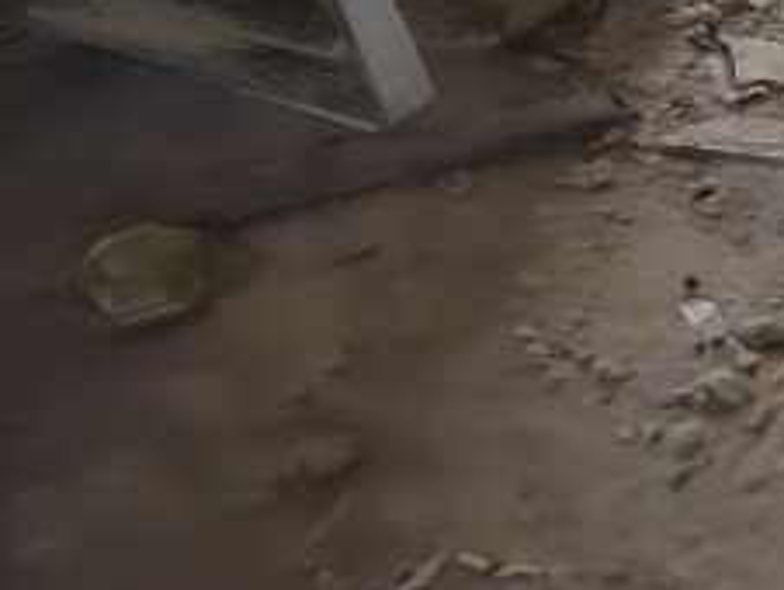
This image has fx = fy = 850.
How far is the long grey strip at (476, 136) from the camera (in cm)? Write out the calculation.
Physical size: about 43.8 cm
Edge pixels: (211, 199), (623, 102)
Size in the image = sqrt((623 - 211)^2 + (199 - 102)^2) = 423 px
Depth = focal length * physical size / size in the image = 850 * 43.8 / 423 = 88.0 cm
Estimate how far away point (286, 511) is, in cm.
65.9
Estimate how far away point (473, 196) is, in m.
0.837
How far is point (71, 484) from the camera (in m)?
0.694
